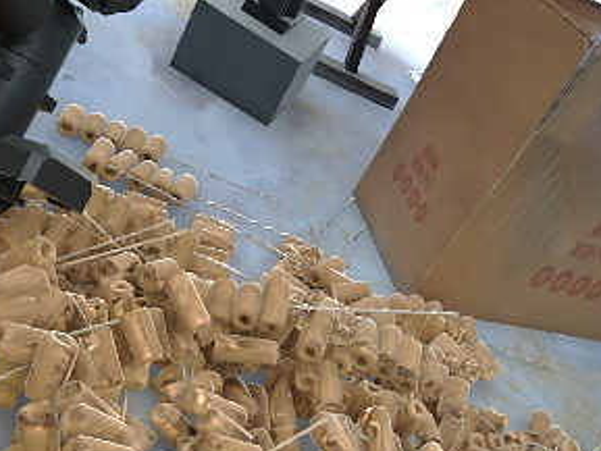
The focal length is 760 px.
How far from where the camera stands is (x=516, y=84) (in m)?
0.704

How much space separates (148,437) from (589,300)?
57.9cm

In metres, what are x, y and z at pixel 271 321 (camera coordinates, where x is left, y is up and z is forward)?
(0.021, -0.070, 0.560)

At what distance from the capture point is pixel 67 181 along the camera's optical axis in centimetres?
51.3

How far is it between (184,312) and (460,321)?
36.2 centimetres

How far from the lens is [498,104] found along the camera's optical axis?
2.373ft

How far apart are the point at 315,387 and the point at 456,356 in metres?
0.162

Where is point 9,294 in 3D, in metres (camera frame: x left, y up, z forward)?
(0.175, -0.042, 0.481)

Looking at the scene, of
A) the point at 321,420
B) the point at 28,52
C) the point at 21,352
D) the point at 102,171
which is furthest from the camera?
the point at 102,171

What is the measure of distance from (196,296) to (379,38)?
93.0 cm

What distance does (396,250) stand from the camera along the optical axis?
82.9 cm

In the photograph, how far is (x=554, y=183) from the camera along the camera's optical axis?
73.3 cm

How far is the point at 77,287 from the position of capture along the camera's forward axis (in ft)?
1.961

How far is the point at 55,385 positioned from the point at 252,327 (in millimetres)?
153

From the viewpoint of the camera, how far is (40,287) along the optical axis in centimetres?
49.4

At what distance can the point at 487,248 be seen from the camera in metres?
0.770

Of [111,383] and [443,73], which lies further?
[443,73]

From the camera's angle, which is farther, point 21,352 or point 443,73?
point 443,73

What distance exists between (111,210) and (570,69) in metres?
0.408

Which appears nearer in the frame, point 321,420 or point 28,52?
point 321,420

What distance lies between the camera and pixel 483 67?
748 millimetres

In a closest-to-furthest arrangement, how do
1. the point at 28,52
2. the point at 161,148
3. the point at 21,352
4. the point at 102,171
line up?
the point at 21,352
the point at 28,52
the point at 102,171
the point at 161,148

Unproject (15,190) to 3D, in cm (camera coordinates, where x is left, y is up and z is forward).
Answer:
(19.4, 2.4, 54.5)
